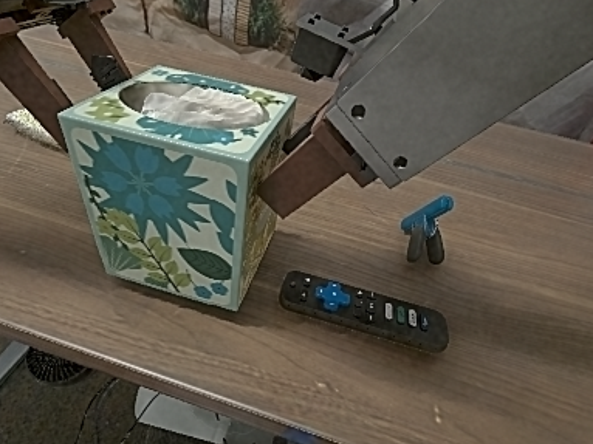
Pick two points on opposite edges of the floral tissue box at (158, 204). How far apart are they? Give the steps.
Actual size: about 16.2 cm
Edge pixels: (141, 284), (188, 72)
Size in pixels = sqrt((188 - 141)^2 + (284 - 72)^2) = 217 px
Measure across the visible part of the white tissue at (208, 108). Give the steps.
Actual size: about 7.9 cm
Edge pixels: (144, 102), (262, 113)
Size in pixels = sqrt((262 - 144)^2 + (113 - 102)^2) = 119 px
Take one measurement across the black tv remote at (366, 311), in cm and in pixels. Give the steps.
Actual size: about 14.0 cm
Edge pixels: (280, 286), (448, 336)
Size in pixels = sqrt((448 - 280)^2 + (336 - 286)^2) = 175 px
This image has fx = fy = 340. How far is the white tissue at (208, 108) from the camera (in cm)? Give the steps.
Distance = focal length * actual size / size in pixels = 340 * 7.9 / 119 = 22.6 cm
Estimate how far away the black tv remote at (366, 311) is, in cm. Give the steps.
Distance = focal length * actual size / size in pixels = 340 * 14.0 / 175 = 27.2 cm
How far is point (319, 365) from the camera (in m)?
0.262
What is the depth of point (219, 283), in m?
0.249
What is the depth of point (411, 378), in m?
0.265
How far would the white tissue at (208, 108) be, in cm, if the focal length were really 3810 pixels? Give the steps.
Distance = focal length * actual size / size in pixels = 3810 * 7.9 / 119 = 252.9 cm
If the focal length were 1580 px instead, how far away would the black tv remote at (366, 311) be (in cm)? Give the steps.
Distance = focal length * actual size / size in pixels = 1580 * 14.0 / 175 = 126.4 cm
